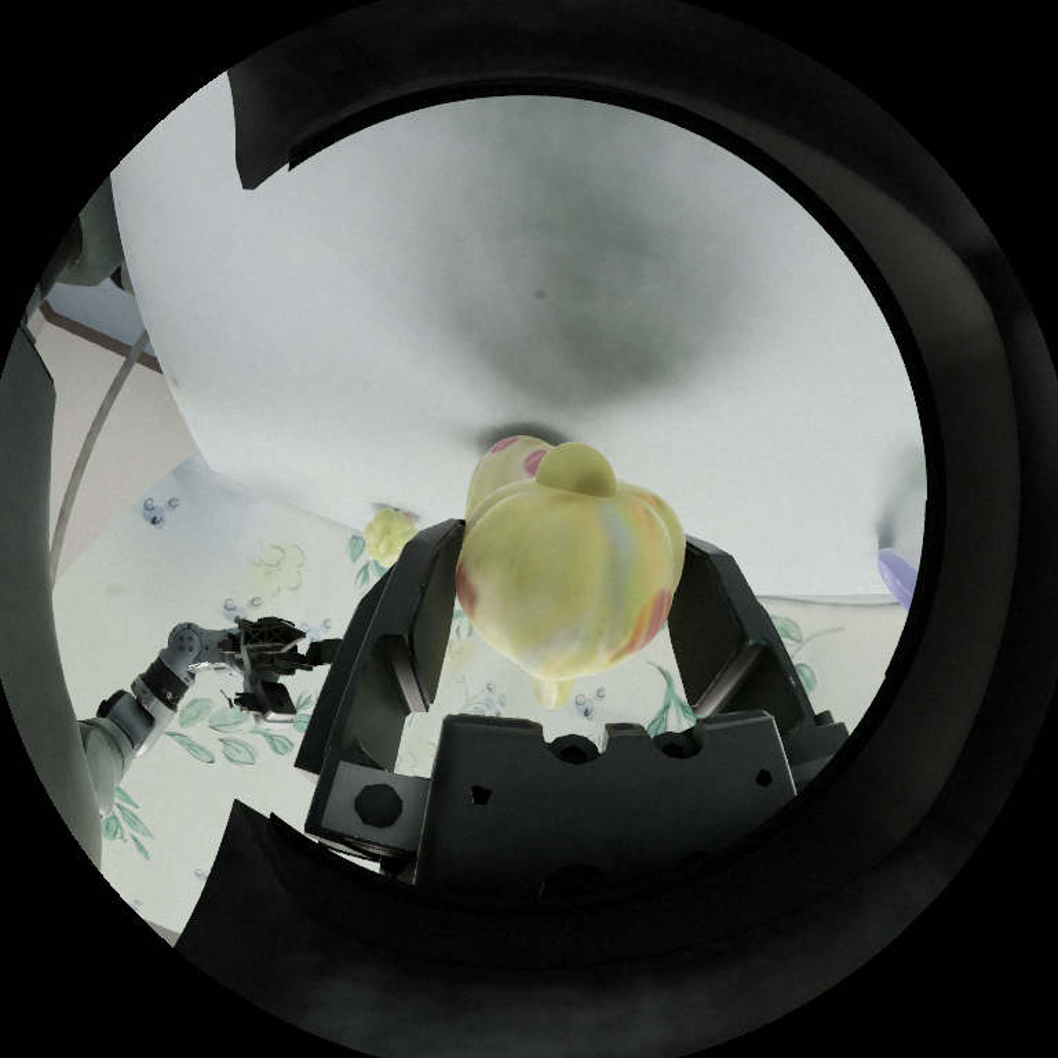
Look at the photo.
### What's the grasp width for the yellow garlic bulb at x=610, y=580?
About 0.054 meters

